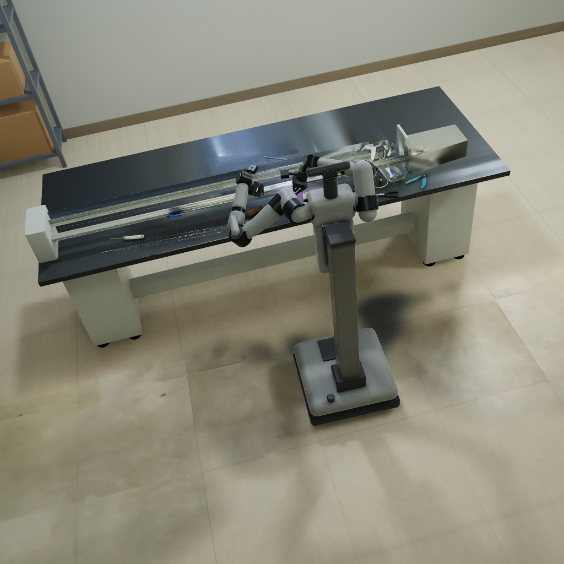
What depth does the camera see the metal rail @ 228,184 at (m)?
3.46 meters

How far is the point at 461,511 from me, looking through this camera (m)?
3.12 meters

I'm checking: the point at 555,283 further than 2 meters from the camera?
Yep

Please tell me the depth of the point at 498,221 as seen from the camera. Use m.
4.51 meters

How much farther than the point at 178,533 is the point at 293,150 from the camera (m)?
0.65 meters

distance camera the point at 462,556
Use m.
2.98 meters

